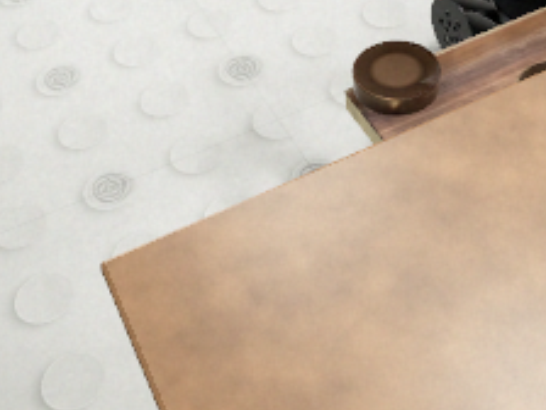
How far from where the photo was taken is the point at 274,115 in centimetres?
163.8

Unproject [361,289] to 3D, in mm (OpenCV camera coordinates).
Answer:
(41, 38, 407)

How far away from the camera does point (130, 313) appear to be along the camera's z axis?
16.20 inches

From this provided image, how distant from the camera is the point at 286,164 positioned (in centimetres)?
156.0

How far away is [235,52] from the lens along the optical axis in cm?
176.1

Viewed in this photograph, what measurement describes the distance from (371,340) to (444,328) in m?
0.032

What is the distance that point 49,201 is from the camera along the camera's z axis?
1.560 metres

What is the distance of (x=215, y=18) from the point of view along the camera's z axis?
1835mm

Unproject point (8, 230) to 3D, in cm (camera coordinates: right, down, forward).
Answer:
(-45.1, 4.1, 152.8)

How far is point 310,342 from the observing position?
39.3 centimetres

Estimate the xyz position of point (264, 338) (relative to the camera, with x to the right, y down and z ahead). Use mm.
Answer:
(-4, 58, 397)

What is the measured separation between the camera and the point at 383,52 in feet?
3.274

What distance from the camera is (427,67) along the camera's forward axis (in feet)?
3.202
